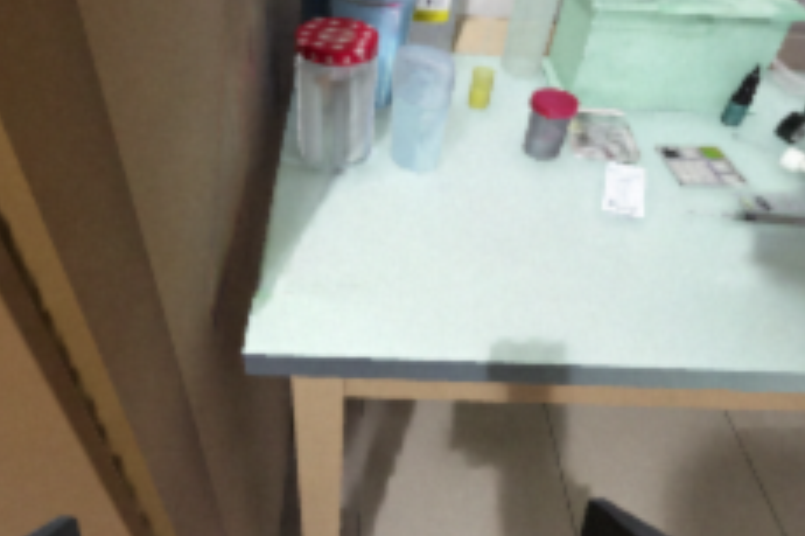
required jaw opening for the glass jar seen at (323, 141):
7.2 centimetres
more remote of the glass jar seen at (323, 141) and the mint green box seen at (631, 64):
the mint green box
